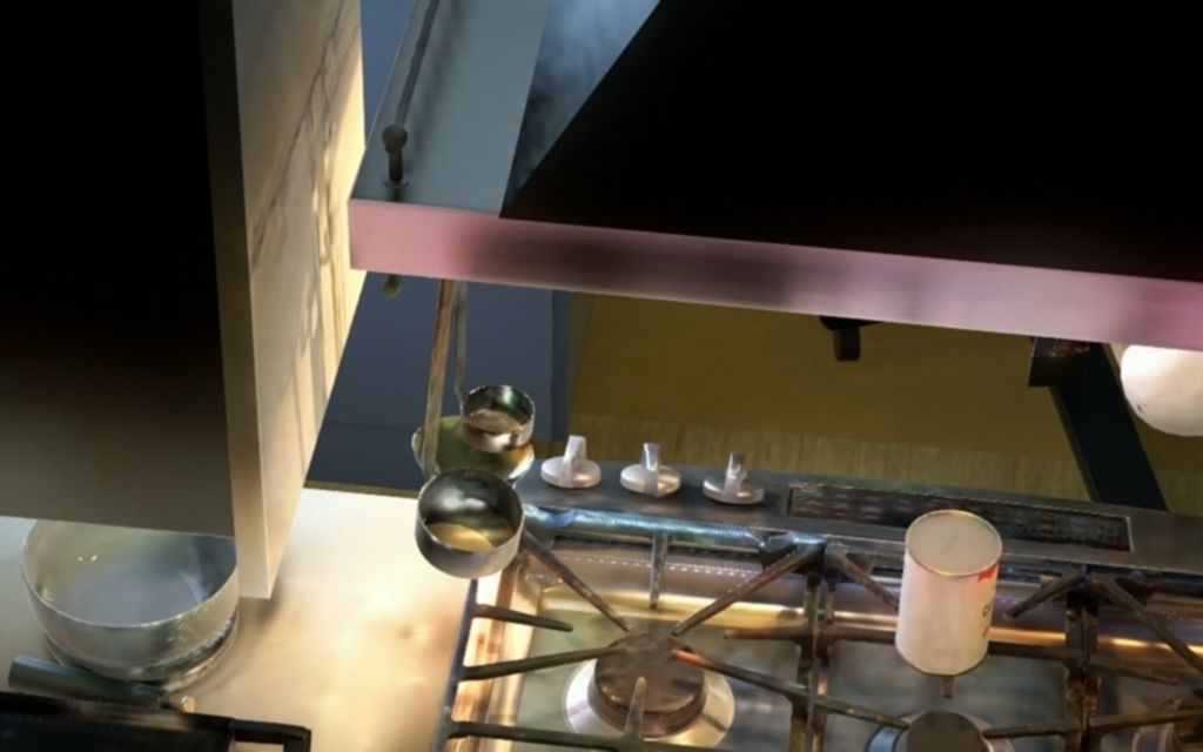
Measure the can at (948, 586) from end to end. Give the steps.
Physical span ≈ 13.3 cm
Edge pixels: (939, 676), (957, 511)
Apparent span = √((957 - 939)² + (676 - 511)²) = 166 px
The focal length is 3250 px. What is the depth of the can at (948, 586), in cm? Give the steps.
Depth = focal length · physical span / apparent span = 3250 · 13.3 / 166 = 260.4 cm
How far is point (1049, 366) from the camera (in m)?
3.05
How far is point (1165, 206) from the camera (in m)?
1.71
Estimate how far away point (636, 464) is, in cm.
280.3
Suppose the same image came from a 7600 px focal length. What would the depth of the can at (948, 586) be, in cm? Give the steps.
Depth = focal length · physical span / apparent span = 7600 · 13.3 / 166 = 608.9 cm
